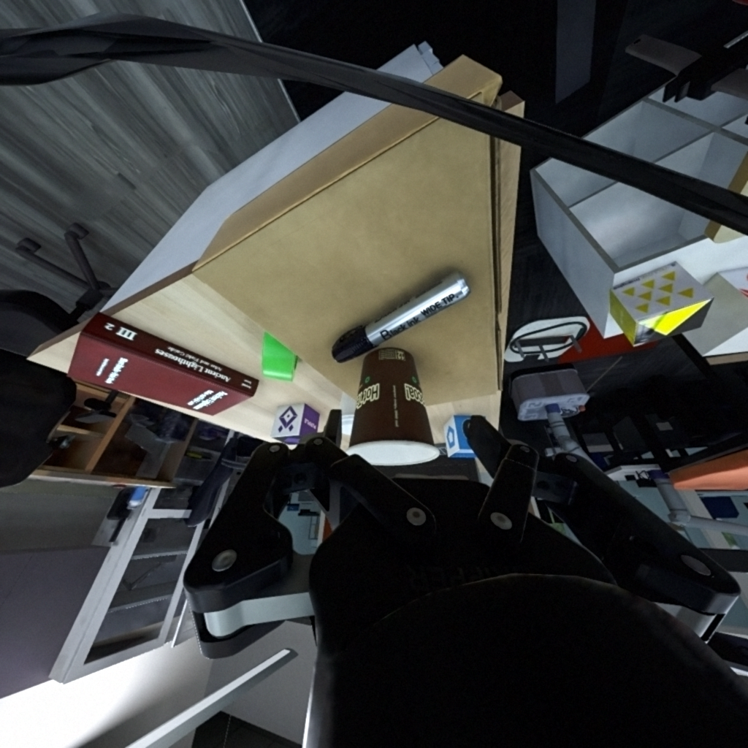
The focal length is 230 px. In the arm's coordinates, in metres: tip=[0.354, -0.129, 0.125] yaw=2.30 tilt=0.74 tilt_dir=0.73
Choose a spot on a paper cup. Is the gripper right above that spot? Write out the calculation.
Paper cup: pixel (403, 413)
Going straight down, the gripper lands at: (398, 332)
Gap right in the image: about 0.007 m
Gap up in the image: about -0.031 m
Image right, in the arm's axes = (cos(yaw), sin(yaw)) = (cos(2.30), sin(2.30)) = (-0.666, 0.746)
Image up, in the arm's axes = (-sin(yaw), cos(yaw)) = (-0.746, -0.666)
Move = gap right * image right + gap up * image up = 0.007 * (-0.666, 0.746) + (-0.031) * (-0.746, -0.666) = (0.018, 0.026) m
Goal = tip + move = (0.354, -0.129) + (0.018, 0.026) = (0.372, -0.103) m
Distance to move = sqrt(0.018^2 + 0.026^2) = 0.032 m
Lined up (within 0.02 m)? 0.032 >= 0.02, so no
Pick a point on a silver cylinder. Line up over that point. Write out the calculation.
Silver cylinder: pixel (440, 300)
Going straight down, the gripper lands at: (398, 332)
Gap right in the image: about 0.024 m
Gap up in the image: about 0.044 m
Image right, in the arm's axes = (cos(yaw), sin(yaw)) = (cos(2.30), sin(2.30)) = (-0.666, 0.746)
Image up, in the arm's axes = (-sin(yaw), cos(yaw)) = (-0.746, -0.666)
Move = gap right * image right + gap up * image up = 0.024 * (-0.666, 0.746) + 0.044 * (-0.746, -0.666) = (-0.049, -0.011) m
Goal = tip + move = (0.354, -0.129) + (-0.049, -0.011) = (0.305, -0.140) m
Distance to move = sqrt((-0.049)^2 + (-0.011)^2) = 0.050 m
Lined up before moving (within 0.02 m)? 0.050 >= 0.02, so no
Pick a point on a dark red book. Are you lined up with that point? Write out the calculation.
Dark red book: pixel (169, 372)
Going straight down, the gripper lands at: (398, 332)
Gap right in the image: about -0.357 m
Gap up in the image: about -0.195 m
Image right, in the arm's axes = (cos(yaw), sin(yaw)) = (cos(2.30), sin(2.30)) = (-0.666, 0.746)
Image up, in the arm's axes = (-sin(yaw), cos(yaw)) = (-0.746, -0.666)
Move = gap right * image right + gap up * image up = -0.357 * (-0.666, 0.746) + (-0.195) * (-0.746, -0.666) = (0.383, -0.136) m
Goal = tip + move = (0.354, -0.129) + (0.383, -0.136) = (0.737, -0.265) m
Distance to move = sqrt(0.383^2 + (-0.136)^2) = 0.406 m
Lined up (within 0.02 m)? 0.406 >= 0.02, so no
